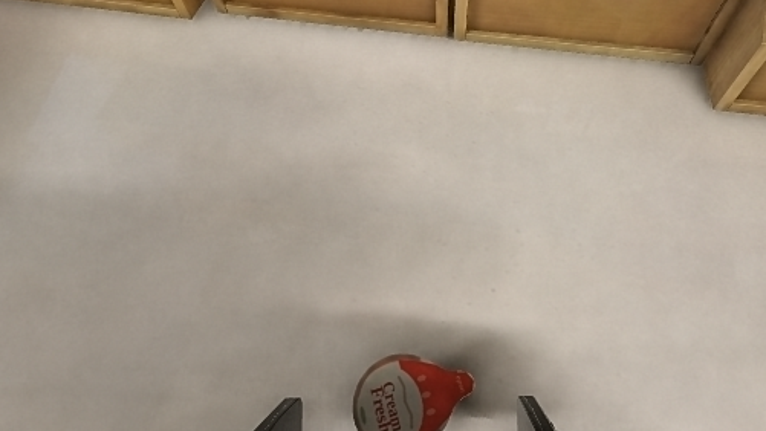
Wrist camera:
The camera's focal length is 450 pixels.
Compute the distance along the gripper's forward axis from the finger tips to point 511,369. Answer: 0.026 m.
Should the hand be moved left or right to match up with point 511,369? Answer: Right.
